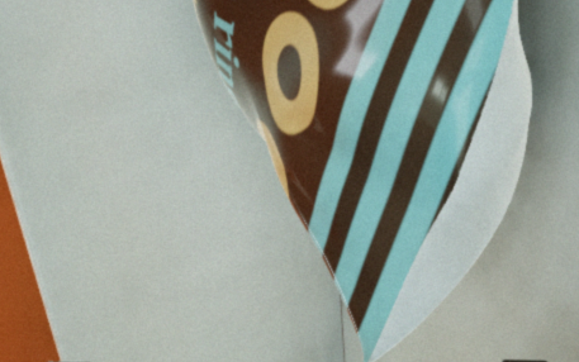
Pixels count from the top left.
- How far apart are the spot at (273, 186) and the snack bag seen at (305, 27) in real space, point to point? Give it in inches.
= 4.8
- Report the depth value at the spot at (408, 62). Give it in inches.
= 4.9
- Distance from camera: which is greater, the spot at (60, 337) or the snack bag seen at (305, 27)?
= spot at (60, 337)
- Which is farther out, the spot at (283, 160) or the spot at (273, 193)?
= spot at (273, 193)
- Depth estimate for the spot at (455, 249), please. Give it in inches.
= 5.3
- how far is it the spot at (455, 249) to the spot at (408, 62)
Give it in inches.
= 1.3
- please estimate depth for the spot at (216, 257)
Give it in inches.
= 10.3
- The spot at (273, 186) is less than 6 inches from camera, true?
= No
